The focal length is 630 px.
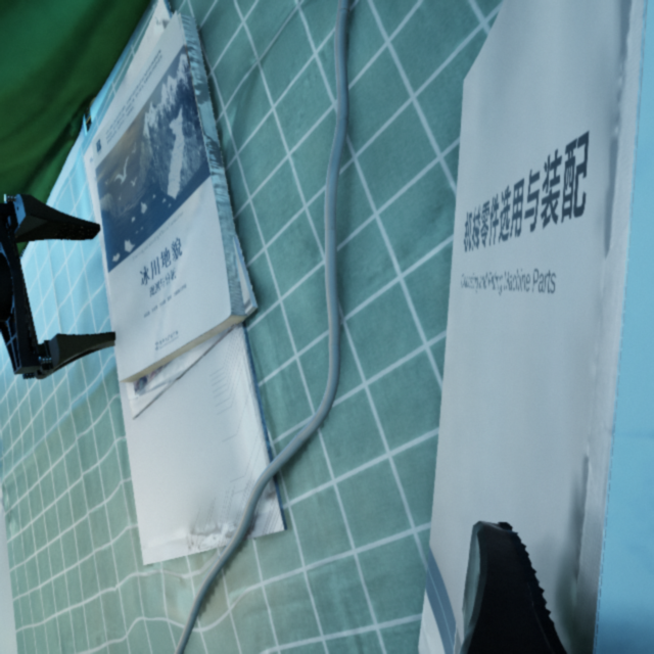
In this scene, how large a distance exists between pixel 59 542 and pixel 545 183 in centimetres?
71.6

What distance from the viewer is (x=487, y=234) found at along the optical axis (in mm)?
207

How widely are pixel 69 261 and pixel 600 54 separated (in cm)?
67.3

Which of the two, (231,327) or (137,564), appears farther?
(137,564)

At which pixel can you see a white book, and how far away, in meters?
(195,488), 0.469 meters

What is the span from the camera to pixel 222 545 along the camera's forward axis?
0.440 metres

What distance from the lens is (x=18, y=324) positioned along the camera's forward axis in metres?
0.493

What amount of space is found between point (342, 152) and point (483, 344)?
17.8 cm

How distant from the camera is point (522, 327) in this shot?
0.153 metres

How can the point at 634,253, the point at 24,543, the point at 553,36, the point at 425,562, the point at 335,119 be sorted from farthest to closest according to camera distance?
the point at 24,543
the point at 335,119
the point at 425,562
the point at 553,36
the point at 634,253

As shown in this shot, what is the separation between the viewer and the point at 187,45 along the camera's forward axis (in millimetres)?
459

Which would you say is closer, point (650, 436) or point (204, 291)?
point (650, 436)

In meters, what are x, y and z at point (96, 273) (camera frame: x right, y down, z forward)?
(-0.232, -0.054, 0.633)

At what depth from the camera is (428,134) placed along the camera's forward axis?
0.310m

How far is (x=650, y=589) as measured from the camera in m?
0.097

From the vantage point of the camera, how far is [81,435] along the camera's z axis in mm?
658

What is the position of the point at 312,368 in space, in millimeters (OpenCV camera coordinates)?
(-9, 25, 373)

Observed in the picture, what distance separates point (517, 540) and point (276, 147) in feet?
1.119

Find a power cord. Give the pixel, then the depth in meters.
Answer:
(332, 188), 0.338 meters
